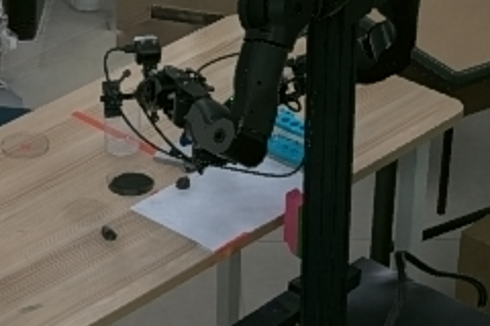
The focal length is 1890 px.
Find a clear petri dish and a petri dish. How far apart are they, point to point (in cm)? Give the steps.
Clear petri dish: pixel (29, 147), depth ≈ 353.9 cm
Petri dish: pixel (125, 176), depth ≈ 343.9 cm
Difference across the image ≈ 18.7 cm
Depth difference = 353.9 - 343.9 = 10.0 cm
Distance = √(difference across the image² + depth difference²) = √(18.7² + 10.0²) = 21.2 cm
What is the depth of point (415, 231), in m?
3.73
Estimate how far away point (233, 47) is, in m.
3.84
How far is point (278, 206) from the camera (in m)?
3.33
